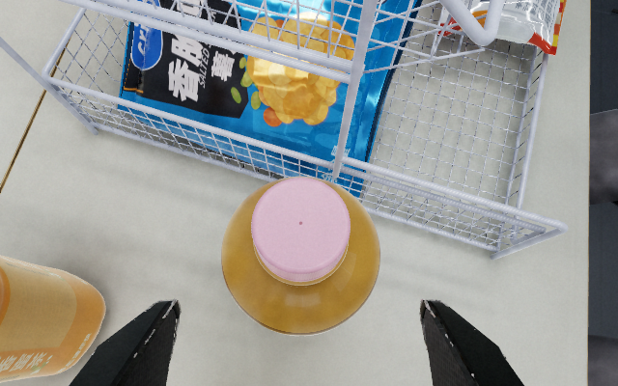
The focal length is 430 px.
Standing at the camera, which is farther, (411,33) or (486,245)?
(411,33)

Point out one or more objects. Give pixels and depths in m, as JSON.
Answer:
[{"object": "white wire basket", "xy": [239, 35], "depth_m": 0.150}]

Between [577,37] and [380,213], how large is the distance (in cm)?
22.5

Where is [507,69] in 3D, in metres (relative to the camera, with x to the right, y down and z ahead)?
(0.154, -0.096, 0.333)

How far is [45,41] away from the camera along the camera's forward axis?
13.26 inches

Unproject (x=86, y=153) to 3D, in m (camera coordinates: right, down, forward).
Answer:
(-0.160, -0.028, 0.308)

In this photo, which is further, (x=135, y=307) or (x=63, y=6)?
(x=63, y=6)

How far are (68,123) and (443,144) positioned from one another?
0.897 feet

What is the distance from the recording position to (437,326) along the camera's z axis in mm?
89

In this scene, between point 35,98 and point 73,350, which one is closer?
point 73,350

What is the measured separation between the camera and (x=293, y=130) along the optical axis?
0.833ft

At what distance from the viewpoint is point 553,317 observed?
0.276 meters

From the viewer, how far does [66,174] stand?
0.303 m

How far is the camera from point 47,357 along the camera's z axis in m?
0.220

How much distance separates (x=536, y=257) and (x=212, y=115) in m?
0.230

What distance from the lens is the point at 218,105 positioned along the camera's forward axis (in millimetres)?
249

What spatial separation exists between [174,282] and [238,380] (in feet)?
0.245

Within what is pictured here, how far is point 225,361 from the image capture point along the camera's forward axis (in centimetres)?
26.6
